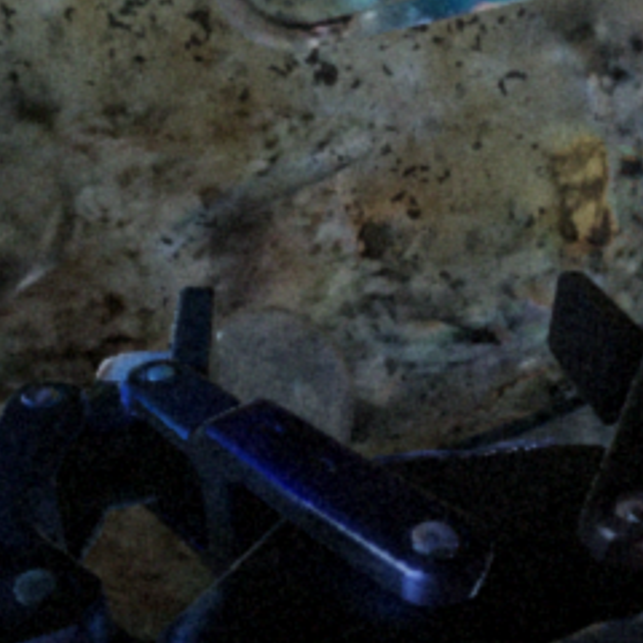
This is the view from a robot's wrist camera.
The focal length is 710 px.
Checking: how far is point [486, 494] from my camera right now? 9.0 centimetres
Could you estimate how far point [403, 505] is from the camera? 7.9 centimetres
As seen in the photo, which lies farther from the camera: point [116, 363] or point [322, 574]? Point [116, 363]
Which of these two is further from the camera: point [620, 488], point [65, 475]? Point [65, 475]
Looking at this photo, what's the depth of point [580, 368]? 15.1 centimetres
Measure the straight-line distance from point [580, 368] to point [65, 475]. 10.9 centimetres
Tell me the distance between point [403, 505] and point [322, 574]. 1.2 centimetres
